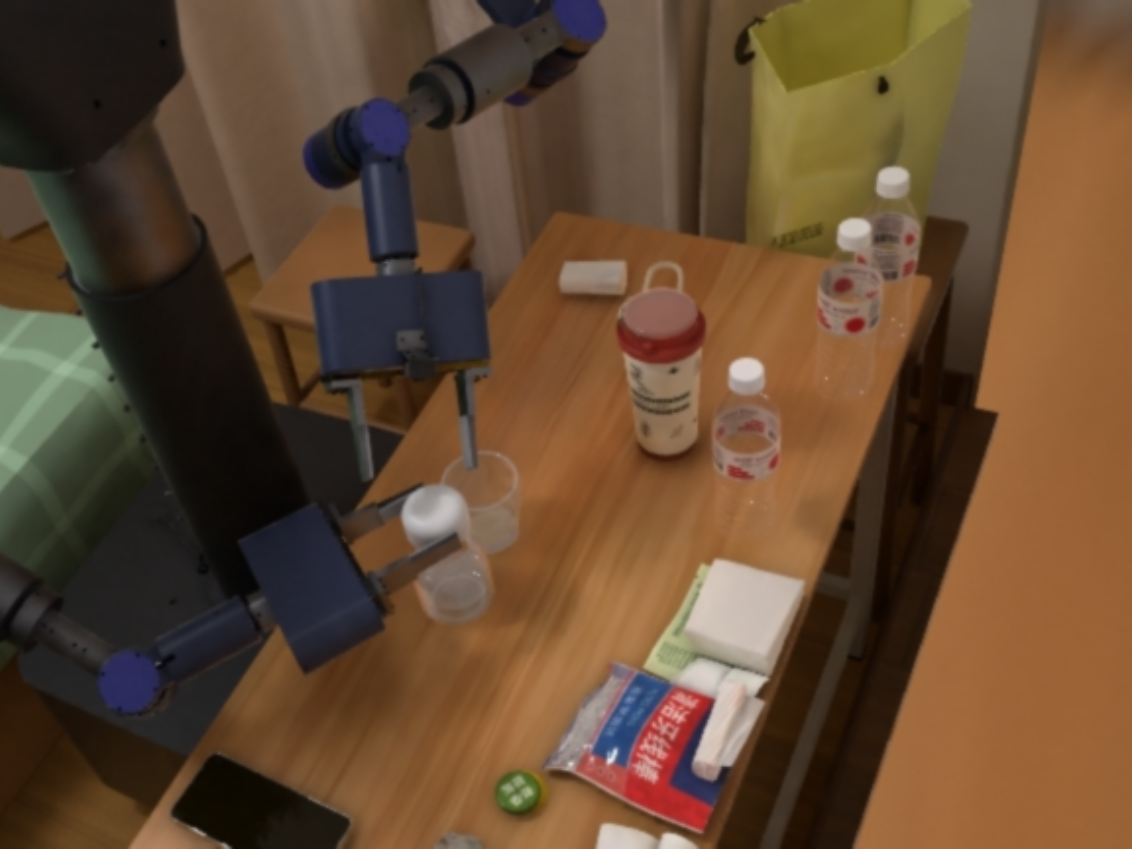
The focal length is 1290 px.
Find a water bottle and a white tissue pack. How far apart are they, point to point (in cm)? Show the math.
Water bottle: at (737, 480), depth ≈ 121.3 cm
White tissue pack: at (734, 598), depth ≈ 120.1 cm
Gap in the image plane ≈ 10.9 cm
Depth gap = 121.3 - 120.1 = 1.2 cm
Straight-line distance = sqrt(gap in the image plane^2 + depth gap^2) = sqrt(10.9^2 + 1.2^2) = 11.0 cm
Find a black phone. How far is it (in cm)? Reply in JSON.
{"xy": [276, 822], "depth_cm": 115.3}
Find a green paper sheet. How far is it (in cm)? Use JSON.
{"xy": [675, 659], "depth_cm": 120.5}
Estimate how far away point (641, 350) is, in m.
1.256
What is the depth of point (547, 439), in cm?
142.8
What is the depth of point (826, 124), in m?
1.470
